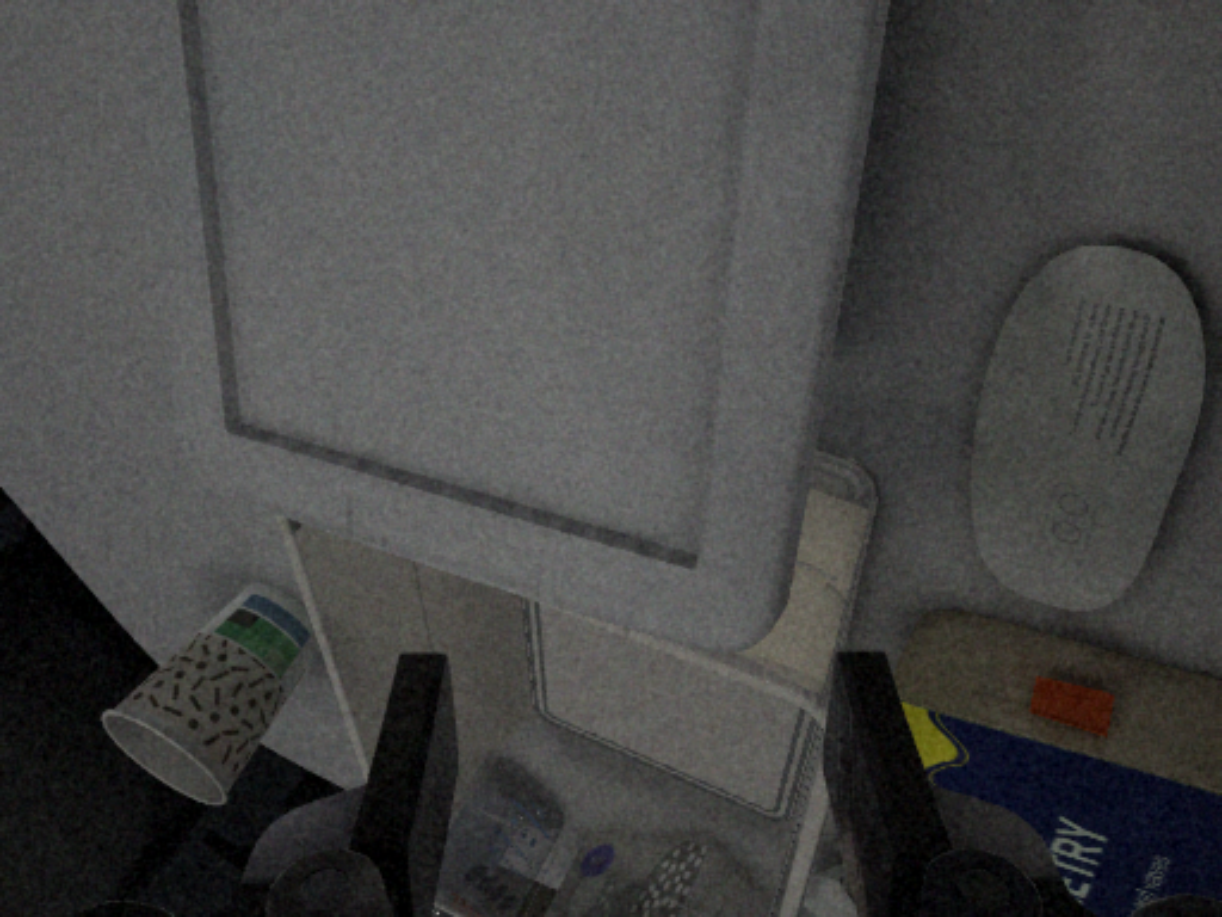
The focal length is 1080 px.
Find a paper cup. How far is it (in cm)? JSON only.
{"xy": [199, 722], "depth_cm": 61.1}
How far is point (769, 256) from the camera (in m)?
0.24
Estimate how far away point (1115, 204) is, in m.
0.29
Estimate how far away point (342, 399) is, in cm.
31.6
